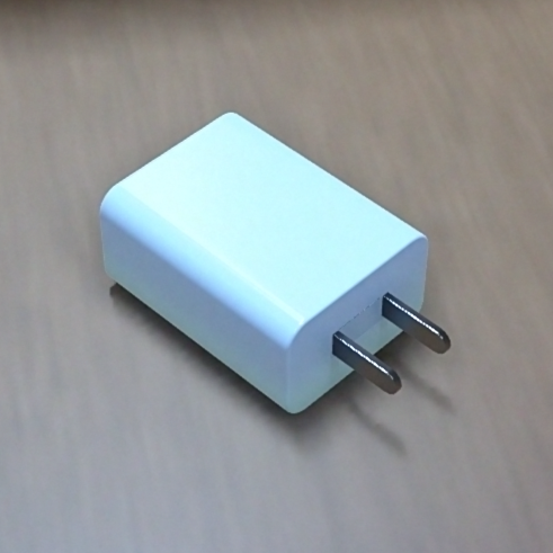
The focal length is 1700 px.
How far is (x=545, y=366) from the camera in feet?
1.00

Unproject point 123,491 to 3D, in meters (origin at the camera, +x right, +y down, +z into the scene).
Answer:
(-0.026, 0.036, 0.286)

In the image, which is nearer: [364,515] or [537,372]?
[364,515]

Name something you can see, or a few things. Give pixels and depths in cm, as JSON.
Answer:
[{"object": "white plug", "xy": [278, 226], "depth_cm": 29.6}]

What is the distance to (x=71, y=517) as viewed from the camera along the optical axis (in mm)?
282

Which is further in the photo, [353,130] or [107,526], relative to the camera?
[353,130]

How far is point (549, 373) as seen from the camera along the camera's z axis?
304 millimetres

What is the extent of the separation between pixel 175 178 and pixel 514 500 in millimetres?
82

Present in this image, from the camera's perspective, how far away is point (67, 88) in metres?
0.36

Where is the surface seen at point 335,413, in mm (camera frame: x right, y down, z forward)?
(10, 24, 298)

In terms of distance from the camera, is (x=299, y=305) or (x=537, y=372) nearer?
(x=299, y=305)

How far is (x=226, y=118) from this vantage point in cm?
31.6

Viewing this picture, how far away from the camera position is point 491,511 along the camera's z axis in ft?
0.93

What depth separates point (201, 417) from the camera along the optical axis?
0.30 m

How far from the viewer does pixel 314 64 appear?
1.197ft

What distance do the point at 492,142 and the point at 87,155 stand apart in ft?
0.27
